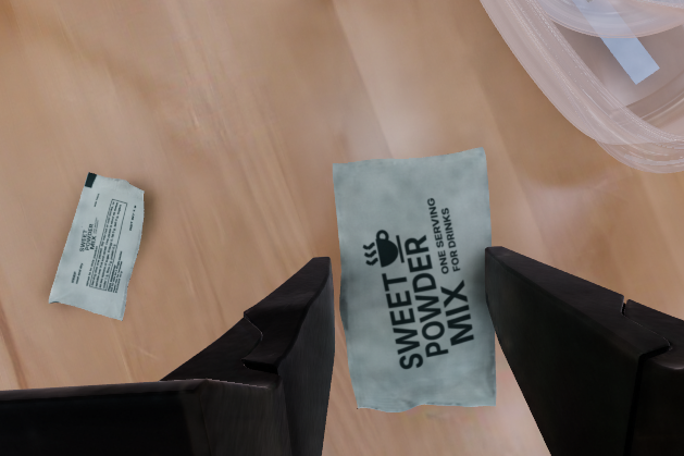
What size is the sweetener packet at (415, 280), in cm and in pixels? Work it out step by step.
Actual size ≈ 5.7 cm
Opposite edges: (409, 157), (422, 404)
Size in the image = √((422 − 409)² + (404 − 157)²) = 247 px
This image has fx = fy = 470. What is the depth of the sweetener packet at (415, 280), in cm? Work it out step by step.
Distance from the camera = focal length × actual size ÷ size in the image = 470 × 5.7 ÷ 247 = 10.8 cm
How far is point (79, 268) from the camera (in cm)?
20.6
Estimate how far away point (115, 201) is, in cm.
20.7
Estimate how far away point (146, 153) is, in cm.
21.0
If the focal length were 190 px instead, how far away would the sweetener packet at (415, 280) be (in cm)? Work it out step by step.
Distance from the camera = focal length × actual size ÷ size in the image = 190 × 5.7 ÷ 247 = 4.4 cm
